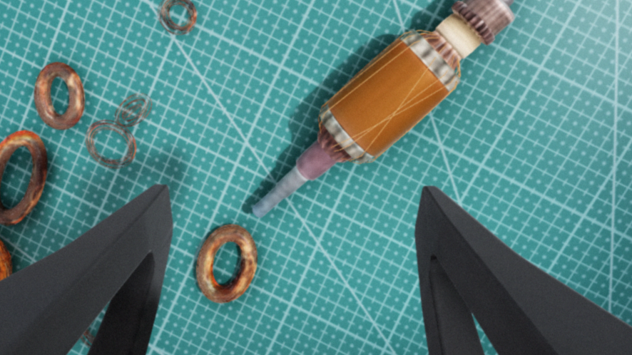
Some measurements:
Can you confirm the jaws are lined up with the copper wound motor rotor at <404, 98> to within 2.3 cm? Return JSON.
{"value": false}
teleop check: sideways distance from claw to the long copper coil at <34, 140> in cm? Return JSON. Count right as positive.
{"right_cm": -13.0}
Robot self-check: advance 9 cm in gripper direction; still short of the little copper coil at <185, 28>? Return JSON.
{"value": true}
